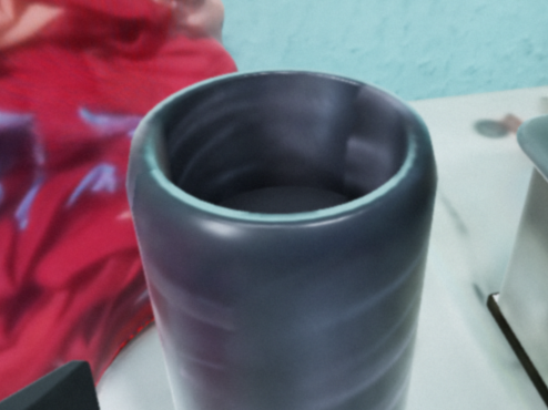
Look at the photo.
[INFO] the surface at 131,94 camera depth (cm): 26.6
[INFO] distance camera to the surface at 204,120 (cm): 14.0
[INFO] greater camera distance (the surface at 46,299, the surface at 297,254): surface at 46,299
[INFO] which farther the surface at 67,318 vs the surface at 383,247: surface at 67,318
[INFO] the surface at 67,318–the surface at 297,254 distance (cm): 19.5
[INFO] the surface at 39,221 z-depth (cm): 27.5
